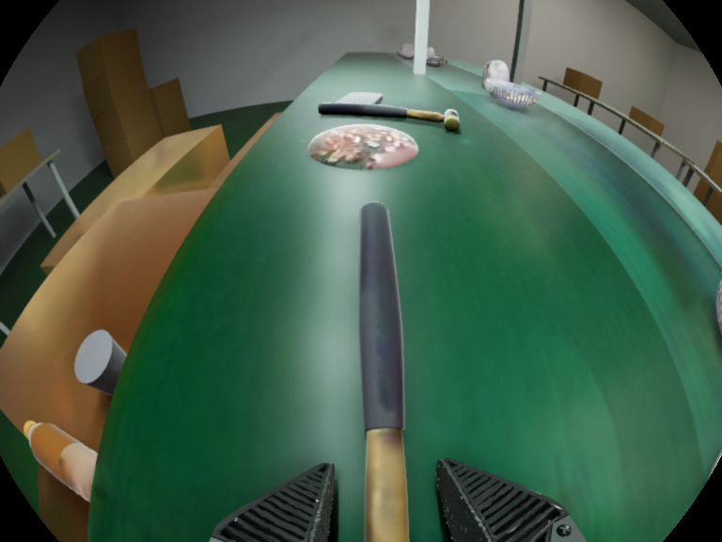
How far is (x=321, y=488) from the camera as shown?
7.0cm

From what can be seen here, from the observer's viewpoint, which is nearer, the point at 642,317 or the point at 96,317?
the point at 642,317

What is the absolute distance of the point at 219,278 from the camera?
17.0 cm

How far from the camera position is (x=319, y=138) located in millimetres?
313

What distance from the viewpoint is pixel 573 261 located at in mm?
180

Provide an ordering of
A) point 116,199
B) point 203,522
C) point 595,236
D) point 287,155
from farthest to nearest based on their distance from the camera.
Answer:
point 116,199
point 287,155
point 595,236
point 203,522

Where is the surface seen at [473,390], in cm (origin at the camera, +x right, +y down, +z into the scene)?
(5.5, 5.8, 12.0)

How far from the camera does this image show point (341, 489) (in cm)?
9.1

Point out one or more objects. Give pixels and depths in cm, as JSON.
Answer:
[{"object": "white fan", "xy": [500, 78], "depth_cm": 59.0}, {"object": "dark handled hammer", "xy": [392, 500], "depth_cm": 7.4}]

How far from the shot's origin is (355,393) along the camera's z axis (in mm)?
121

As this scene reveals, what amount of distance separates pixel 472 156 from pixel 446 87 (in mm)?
576

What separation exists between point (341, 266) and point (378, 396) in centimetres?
9.3

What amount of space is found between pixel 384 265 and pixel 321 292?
4.2cm

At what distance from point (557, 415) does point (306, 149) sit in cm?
34.5

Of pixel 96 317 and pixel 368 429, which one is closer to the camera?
pixel 368 429

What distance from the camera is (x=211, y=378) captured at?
0.404ft

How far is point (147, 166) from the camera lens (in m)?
1.187

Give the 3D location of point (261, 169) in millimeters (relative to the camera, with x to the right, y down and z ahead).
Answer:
(-108, -110, 277)
